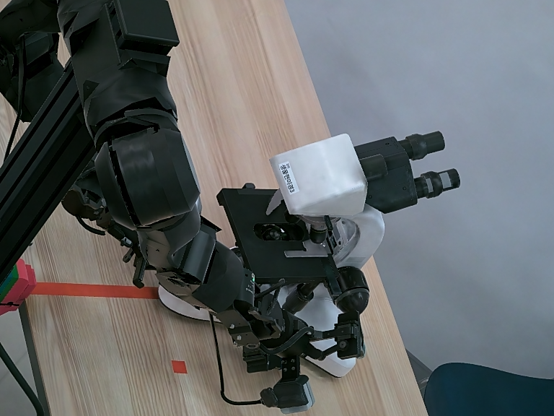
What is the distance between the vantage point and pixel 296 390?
2.374m

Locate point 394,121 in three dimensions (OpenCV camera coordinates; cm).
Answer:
(21.6, -15.8, 334.4)

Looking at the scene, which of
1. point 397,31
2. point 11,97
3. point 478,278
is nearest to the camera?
point 11,97

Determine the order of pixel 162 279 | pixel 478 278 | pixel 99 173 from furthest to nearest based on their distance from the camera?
1. pixel 478 278
2. pixel 162 279
3. pixel 99 173

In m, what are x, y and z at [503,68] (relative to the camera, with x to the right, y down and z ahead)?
(0.395, -0.244, 3.180)

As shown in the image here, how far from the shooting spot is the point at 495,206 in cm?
334.5

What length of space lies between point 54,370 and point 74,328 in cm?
7.7

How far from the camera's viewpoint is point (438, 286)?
11.502 ft

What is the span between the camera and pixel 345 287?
8.136 ft

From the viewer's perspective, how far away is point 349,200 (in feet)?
7.628

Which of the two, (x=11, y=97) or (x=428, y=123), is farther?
(x=428, y=123)

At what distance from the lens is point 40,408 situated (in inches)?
90.30

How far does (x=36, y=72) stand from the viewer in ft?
7.630

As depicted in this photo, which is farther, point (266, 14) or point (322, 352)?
point (266, 14)

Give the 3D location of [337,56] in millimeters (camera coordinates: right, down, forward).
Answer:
(110, -276, 3324)

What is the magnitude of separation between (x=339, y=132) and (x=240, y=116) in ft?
2.105

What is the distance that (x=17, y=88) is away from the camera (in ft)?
7.490

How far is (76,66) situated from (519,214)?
145.4 centimetres

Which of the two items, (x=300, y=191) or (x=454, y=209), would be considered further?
(x=454, y=209)

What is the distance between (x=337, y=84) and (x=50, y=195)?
1.261 meters

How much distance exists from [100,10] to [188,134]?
2.350ft

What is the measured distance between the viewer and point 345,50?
330.9cm

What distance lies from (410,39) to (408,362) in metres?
0.770
